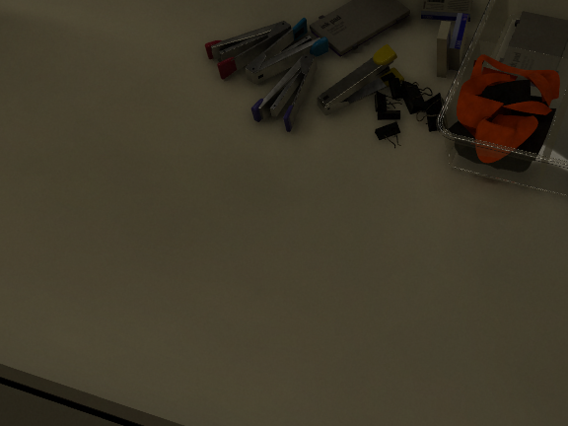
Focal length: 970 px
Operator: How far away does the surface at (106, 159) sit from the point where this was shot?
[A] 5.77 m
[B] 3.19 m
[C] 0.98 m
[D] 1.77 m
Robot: [C] 0.98 m
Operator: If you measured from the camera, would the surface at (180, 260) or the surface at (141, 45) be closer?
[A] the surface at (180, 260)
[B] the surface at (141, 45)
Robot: [A] the surface at (180, 260)
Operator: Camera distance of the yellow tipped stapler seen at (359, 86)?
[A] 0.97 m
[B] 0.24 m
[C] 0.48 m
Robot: [A] 0.97 m
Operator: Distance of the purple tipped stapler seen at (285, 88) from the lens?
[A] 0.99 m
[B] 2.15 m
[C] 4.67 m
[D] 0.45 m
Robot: [A] 0.99 m
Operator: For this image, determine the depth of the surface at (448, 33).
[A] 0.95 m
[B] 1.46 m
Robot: [A] 0.95 m
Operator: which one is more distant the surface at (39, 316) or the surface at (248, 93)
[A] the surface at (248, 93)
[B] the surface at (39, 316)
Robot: [A] the surface at (248, 93)
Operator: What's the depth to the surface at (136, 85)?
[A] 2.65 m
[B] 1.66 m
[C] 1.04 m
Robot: [C] 1.04 m
